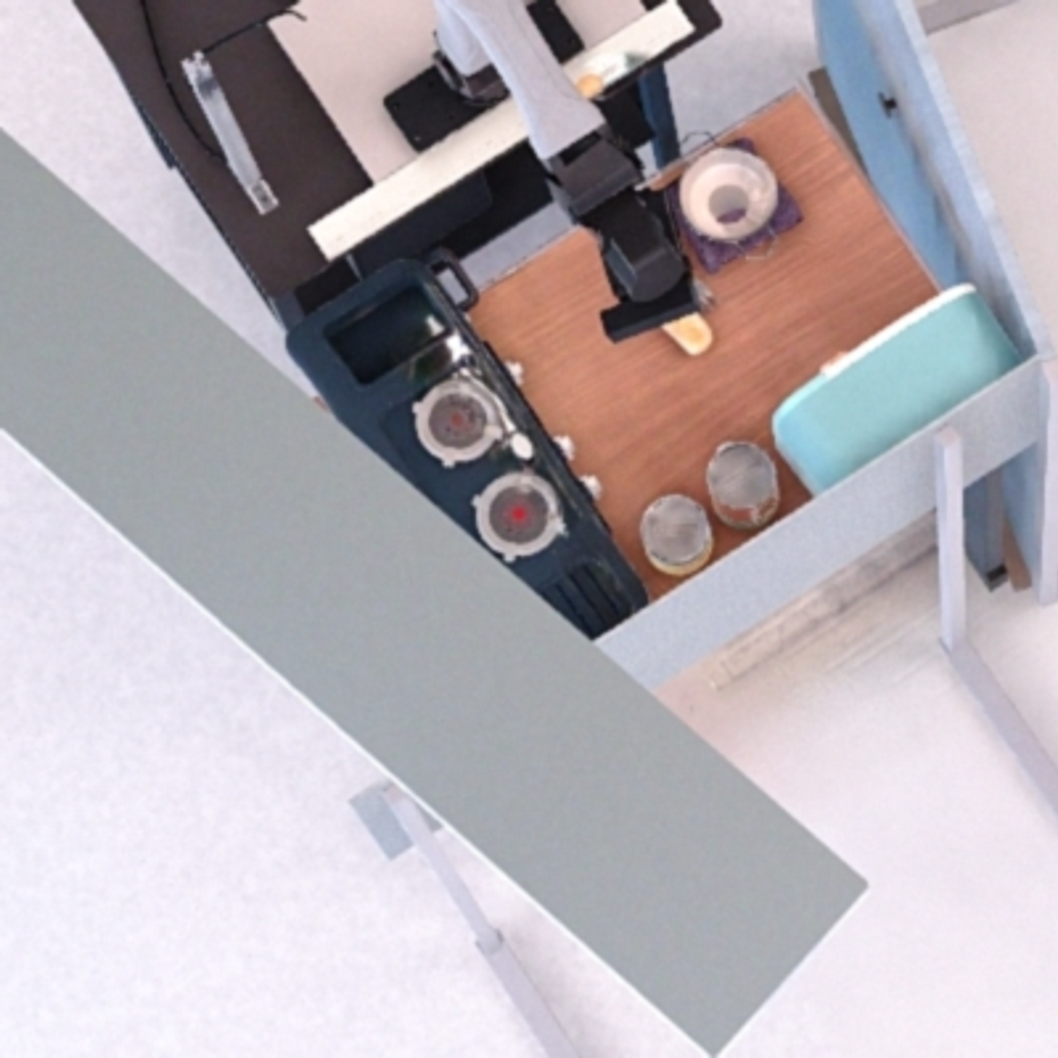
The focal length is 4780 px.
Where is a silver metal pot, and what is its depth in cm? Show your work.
Pixel: (699, 189)
Endpoints: (677, 195), (776, 195)
Size in the image = 776 - 677 = 99 px
Real size: about 9.8 cm
Distance from the camera = focal length * real size / size in the image = 4780 * 9.8 / 99 = 473.2 cm
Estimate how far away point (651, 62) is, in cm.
474.7
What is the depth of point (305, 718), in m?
5.325
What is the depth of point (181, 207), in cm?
547.4
